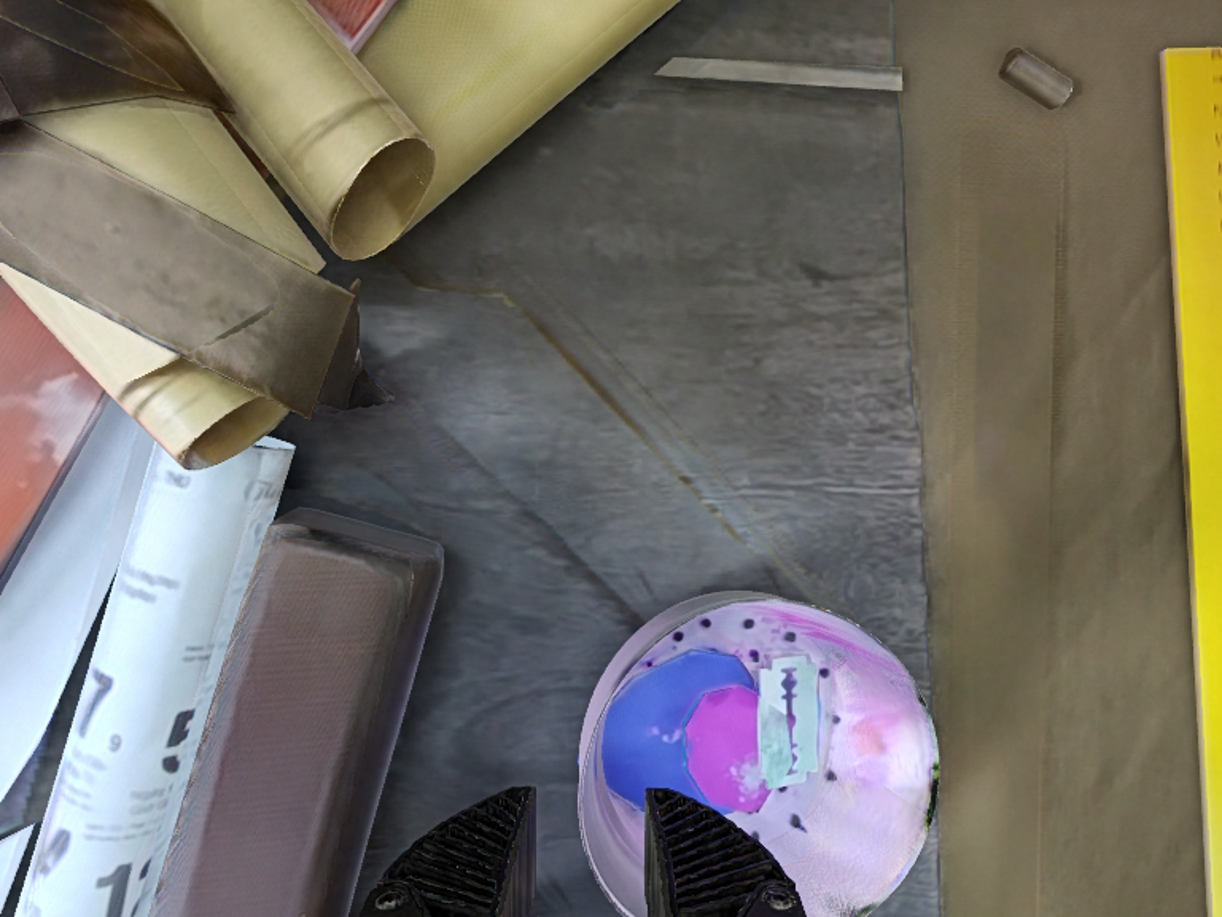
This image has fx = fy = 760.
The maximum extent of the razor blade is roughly 4.3 cm.
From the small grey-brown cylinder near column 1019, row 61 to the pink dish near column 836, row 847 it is 26.4 cm.
